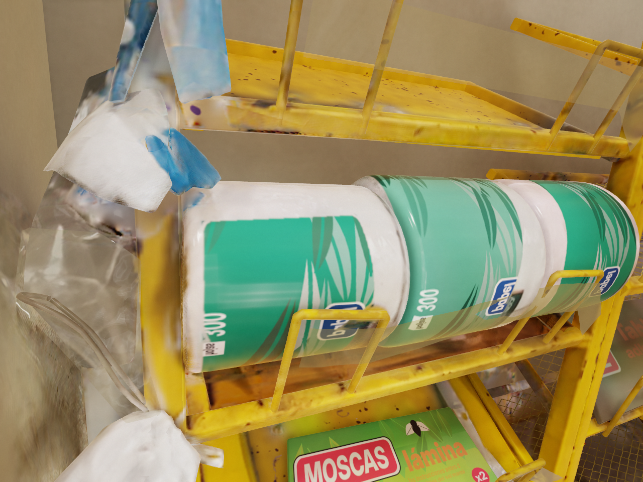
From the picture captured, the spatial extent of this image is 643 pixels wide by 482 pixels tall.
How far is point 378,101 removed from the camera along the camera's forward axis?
26.8 cm

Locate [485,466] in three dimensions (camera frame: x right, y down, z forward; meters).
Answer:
(0.143, 0.197, 0.329)

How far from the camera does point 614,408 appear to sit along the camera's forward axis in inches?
14.87

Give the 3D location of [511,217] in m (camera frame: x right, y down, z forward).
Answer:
(0.109, -0.013, 0.217)

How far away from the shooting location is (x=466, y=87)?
39.1cm

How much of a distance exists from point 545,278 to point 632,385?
29.7 cm

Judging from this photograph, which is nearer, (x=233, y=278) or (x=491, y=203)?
(x=233, y=278)

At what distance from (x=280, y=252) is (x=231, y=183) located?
4.7cm

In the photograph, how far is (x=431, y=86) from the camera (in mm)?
376

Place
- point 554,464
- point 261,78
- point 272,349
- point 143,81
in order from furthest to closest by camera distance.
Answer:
1. point 554,464
2. point 261,78
3. point 272,349
4. point 143,81

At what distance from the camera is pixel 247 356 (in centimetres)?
17.2

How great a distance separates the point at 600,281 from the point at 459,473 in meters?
0.195

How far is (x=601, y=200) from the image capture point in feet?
0.866

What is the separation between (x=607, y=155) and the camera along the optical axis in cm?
26.9

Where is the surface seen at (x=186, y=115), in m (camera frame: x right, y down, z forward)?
(-0.054, -0.051, 0.152)

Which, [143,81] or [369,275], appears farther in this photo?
[369,275]

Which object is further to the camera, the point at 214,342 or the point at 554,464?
the point at 554,464

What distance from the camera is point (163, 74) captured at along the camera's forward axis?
14.4cm

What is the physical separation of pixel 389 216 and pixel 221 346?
0.101 meters

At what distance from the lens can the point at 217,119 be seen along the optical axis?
158 millimetres

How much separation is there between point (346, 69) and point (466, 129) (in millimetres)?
168

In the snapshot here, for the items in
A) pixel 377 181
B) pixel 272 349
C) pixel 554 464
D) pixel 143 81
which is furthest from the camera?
pixel 554 464

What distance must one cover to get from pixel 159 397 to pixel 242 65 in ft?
0.726
